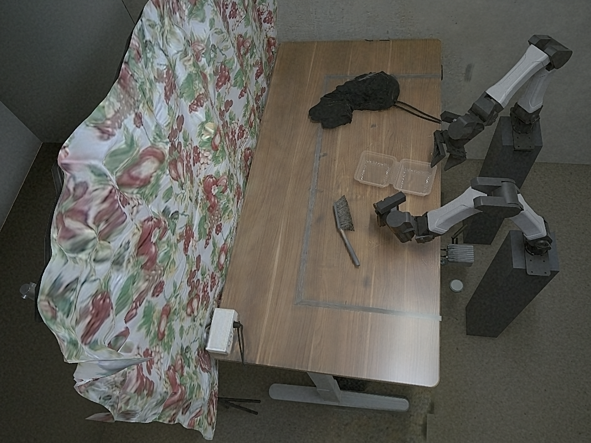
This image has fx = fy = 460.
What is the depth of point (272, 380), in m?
2.300
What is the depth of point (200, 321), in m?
1.489
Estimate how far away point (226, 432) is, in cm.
221.7
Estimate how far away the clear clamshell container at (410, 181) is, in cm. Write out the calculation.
True span ≈ 28.2 cm
Opposite edges: (357, 166), (433, 180)
Span in the image = √((433 - 357)² + (180 - 166)²) = 77 px
Depth = focal length · true span / span in the image = 460 · 28.2 / 77 = 168.5 cm
